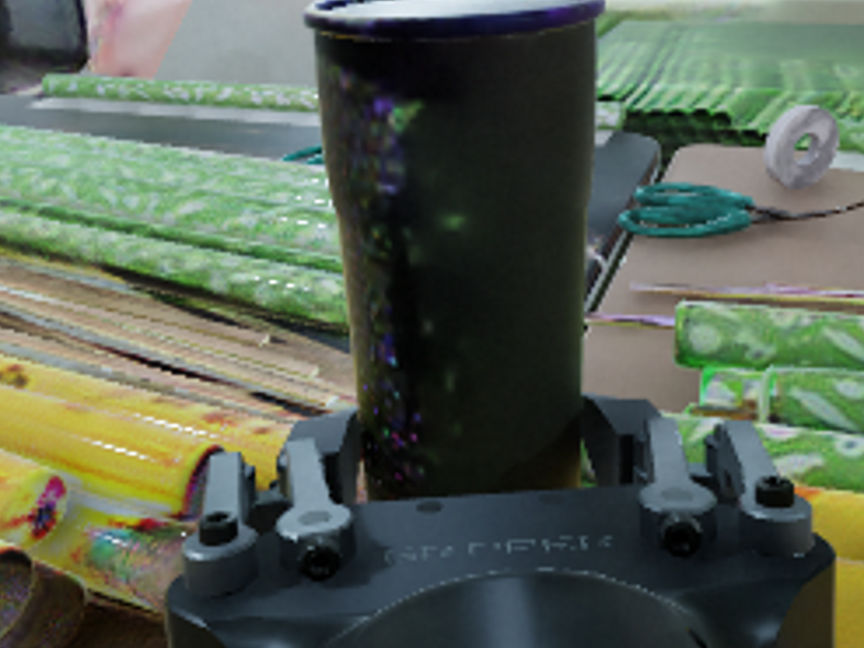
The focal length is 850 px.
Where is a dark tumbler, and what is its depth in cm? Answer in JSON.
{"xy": [438, 180], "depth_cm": 16.0}
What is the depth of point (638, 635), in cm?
8.2
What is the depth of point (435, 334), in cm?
17.5
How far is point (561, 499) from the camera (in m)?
0.14
